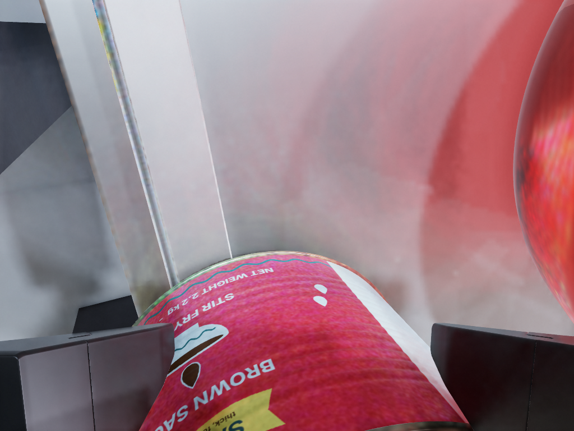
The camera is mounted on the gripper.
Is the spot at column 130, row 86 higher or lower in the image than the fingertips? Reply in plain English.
In the image, the spot at column 130, row 86 appears higher than the fingertips.
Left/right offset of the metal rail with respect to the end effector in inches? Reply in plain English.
I need to move sideways to line up with the metal rail, and the move is 2.4 inches to the left.
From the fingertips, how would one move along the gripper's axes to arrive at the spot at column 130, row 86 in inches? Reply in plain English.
Along the gripper's own axes, the spot at column 130, row 86 is offset from the fingertips by 2.6 inches to the left, 3.2 inches up and 2.1 inches forward.
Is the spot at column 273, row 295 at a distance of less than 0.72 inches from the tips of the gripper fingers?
No.
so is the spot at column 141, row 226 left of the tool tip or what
Yes.
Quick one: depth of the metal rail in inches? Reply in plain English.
As far as I can tell, the metal rail is 7.5 inches from the camera.
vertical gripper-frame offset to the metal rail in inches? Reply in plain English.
The up/down move of the end effector in its own frame that lines it up with the metal rail is 2.8 inches up.
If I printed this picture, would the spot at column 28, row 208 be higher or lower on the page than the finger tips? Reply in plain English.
In the picture, the spot at column 28, row 208 appears higher than the finger tips.
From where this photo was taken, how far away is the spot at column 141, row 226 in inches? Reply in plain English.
Along the camera's viewing axis, the spot at column 141, row 226 is 9.0 inches out.
